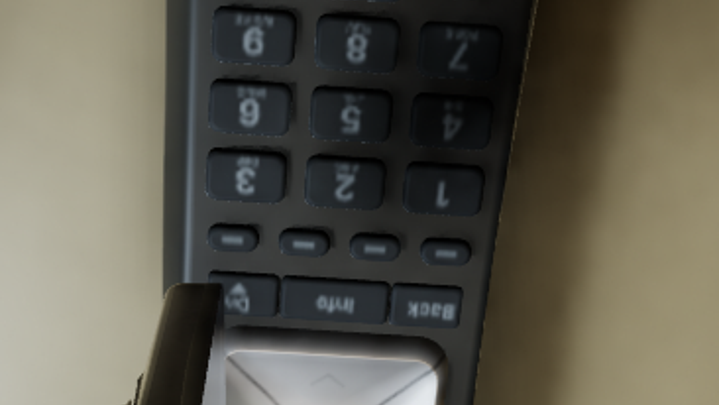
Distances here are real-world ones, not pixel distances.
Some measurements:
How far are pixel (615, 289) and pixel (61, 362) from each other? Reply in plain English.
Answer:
Best guess: 9.0 cm.
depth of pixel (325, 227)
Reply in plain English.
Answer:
It's roughly 17.5 cm from the lens.
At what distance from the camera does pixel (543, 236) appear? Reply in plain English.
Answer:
About 20.3 cm.
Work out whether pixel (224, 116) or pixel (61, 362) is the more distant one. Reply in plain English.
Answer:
I'd go with pixel (61, 362).
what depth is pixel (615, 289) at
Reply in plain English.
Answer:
Depth: 20.7 cm.
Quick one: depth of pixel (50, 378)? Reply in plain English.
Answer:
That's 20.8 cm.
